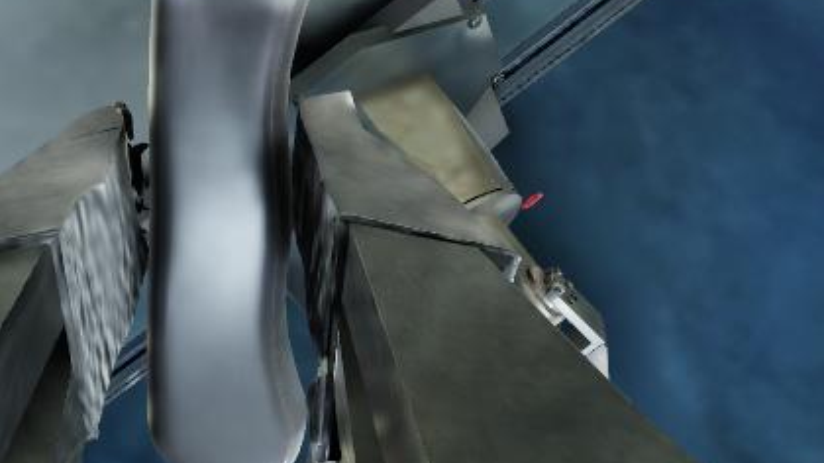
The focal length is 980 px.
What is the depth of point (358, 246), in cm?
7.5
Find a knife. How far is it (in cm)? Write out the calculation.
Location: (205, 87)
Endpoints: (151, 9), (304, 12)
Apparent size = √((304 − 151)² + (12 − 9)²) = 153 px
True size ≈ 1.4 cm
Distance = focal length × true size ÷ apparent size = 980 × 1.4 ÷ 153 = 9.0 cm
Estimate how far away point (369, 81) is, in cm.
46.5
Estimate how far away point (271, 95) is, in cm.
9.1
